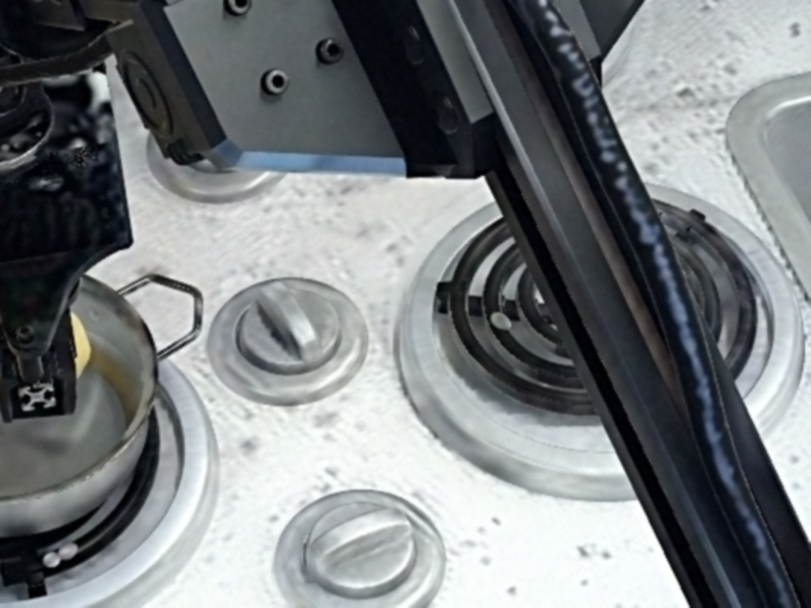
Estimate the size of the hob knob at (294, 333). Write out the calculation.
Real size ≈ 3.5 cm
Edges: (242, 318), (339, 346)
Size in the image = √((339 - 242)² + (346 - 318)²) = 101 px
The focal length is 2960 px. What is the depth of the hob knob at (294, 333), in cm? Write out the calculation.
Depth = focal length × real size / size in the image = 2960 × 3.5 / 101 = 102.6 cm
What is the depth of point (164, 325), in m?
1.017
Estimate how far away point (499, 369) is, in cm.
97.0
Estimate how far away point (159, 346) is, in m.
1.011
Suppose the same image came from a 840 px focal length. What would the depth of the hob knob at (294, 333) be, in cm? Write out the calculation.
Depth = focal length × real size / size in the image = 840 × 3.5 / 101 = 29.1 cm
